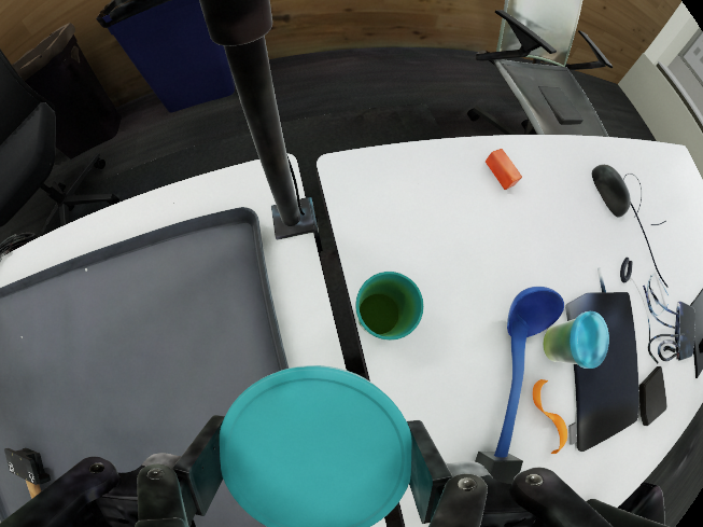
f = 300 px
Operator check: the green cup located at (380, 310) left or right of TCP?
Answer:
Right
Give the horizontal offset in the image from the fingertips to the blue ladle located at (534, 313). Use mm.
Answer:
Right: 272 millimetres
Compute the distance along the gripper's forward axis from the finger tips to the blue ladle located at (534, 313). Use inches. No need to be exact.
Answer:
9 inches
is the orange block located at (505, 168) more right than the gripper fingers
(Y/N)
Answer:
Y
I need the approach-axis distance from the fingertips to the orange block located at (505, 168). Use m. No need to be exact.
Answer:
0.28 metres
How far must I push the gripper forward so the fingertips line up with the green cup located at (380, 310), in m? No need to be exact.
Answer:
0.24 metres
